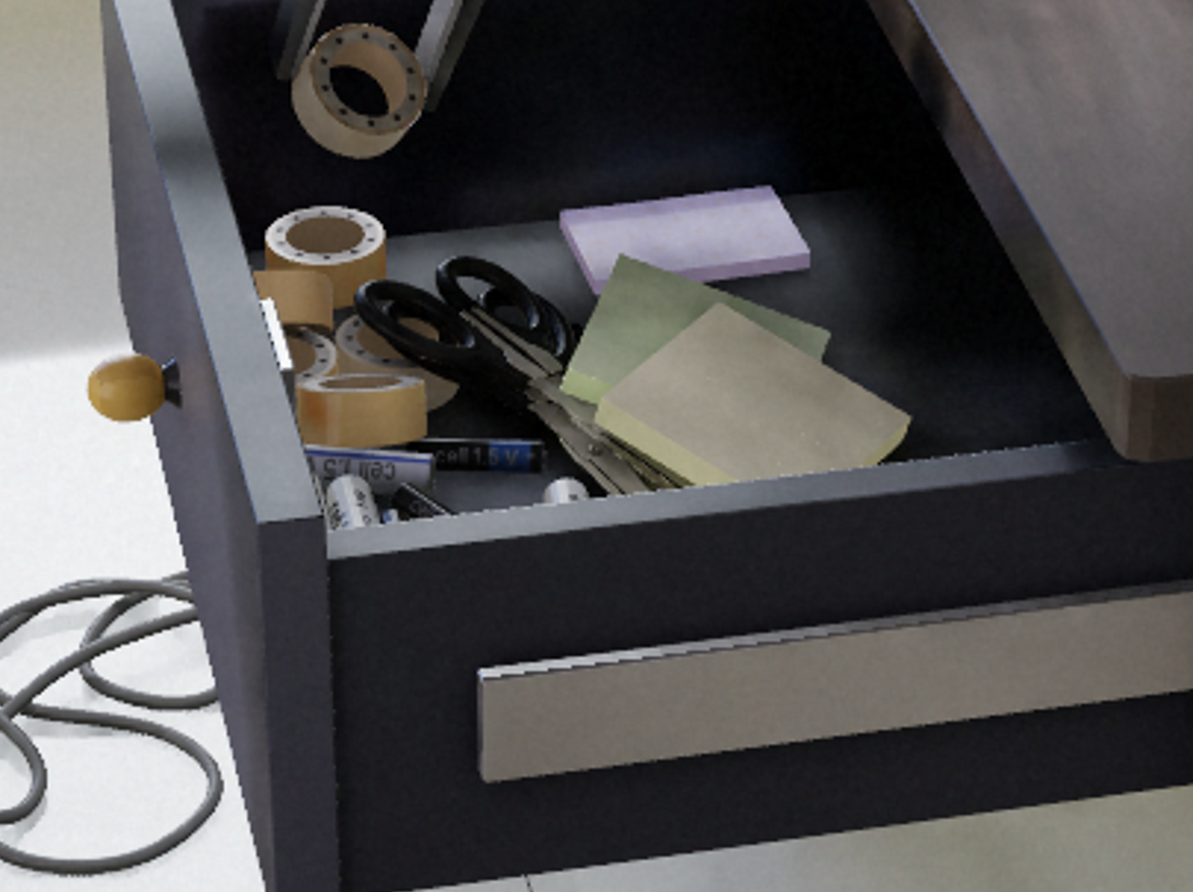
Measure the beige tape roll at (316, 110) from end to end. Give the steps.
Actual size ≈ 4.5 cm
Endpoints: (312, 137), (406, 44)
Size in the image = sqrt((406 - 312)^2 + (137 - 44)^2) = 132 px
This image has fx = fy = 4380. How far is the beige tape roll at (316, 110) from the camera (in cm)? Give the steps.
Distance from the camera = focal length * actual size / size in the image = 4380 * 4.5 / 132 = 149.3 cm
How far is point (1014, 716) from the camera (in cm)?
125.6
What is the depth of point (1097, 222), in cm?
121.7
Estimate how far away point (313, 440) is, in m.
1.391
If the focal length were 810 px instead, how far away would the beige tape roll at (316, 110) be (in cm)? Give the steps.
Distance from the camera = focal length * actual size / size in the image = 810 * 4.5 / 132 = 27.6 cm
